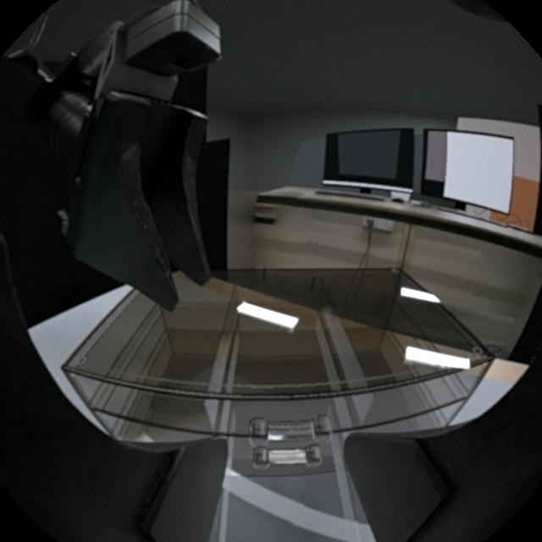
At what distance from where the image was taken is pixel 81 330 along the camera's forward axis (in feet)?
0.866

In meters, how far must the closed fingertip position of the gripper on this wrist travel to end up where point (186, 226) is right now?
0.137

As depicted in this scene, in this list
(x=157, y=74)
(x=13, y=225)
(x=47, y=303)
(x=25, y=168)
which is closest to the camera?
(x=157, y=74)

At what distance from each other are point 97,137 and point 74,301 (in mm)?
1408

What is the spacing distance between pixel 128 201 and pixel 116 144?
0.097ft

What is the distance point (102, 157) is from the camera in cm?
8.5

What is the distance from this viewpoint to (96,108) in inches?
3.06

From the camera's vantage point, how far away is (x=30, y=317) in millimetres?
820

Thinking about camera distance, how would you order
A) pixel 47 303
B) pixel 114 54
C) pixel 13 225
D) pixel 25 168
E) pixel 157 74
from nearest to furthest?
pixel 114 54 < pixel 157 74 < pixel 25 168 < pixel 13 225 < pixel 47 303

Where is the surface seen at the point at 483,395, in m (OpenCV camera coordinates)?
(0.225, 0.133, 0.154)

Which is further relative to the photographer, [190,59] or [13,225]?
[13,225]

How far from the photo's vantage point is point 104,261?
117mm

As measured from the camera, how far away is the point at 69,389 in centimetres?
16.7

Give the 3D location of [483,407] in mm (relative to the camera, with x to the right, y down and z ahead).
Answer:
(215, 138, 141)

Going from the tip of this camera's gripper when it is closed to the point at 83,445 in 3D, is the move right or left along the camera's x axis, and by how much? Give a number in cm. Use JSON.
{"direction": "left", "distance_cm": 3.2}

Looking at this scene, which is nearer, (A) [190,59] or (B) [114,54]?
(B) [114,54]

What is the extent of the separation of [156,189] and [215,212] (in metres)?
0.898

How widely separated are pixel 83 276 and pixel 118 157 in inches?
55.77

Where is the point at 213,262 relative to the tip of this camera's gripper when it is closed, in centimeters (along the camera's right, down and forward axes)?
(-28.3, -11.7, 103.8)

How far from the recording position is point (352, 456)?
7.6 cm

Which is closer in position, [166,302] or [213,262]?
[166,302]

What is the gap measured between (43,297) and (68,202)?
1.374 meters

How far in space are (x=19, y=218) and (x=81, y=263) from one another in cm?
47.3

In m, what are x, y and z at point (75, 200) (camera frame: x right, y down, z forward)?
(-0.110, -0.040, 0.097)

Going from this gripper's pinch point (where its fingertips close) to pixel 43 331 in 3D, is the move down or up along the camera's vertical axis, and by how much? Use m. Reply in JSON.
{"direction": "down", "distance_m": 0.022}

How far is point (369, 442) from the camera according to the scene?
0.205ft

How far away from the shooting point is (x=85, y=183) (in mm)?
91
